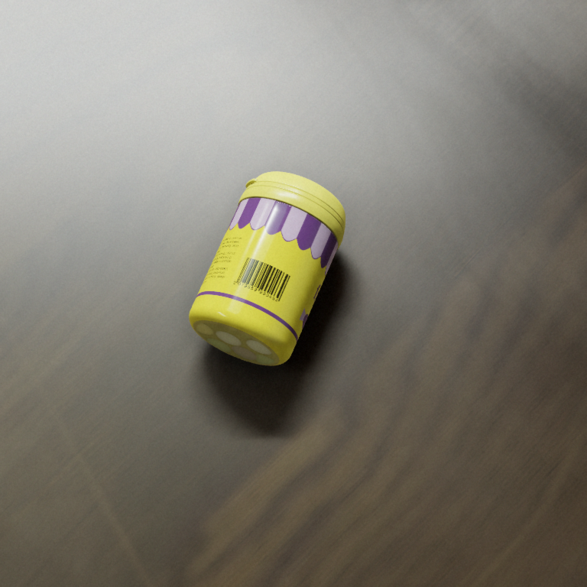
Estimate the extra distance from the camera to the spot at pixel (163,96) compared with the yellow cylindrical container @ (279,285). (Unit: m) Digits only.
0.101
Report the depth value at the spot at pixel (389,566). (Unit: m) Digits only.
0.667
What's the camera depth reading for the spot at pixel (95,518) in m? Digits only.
0.673
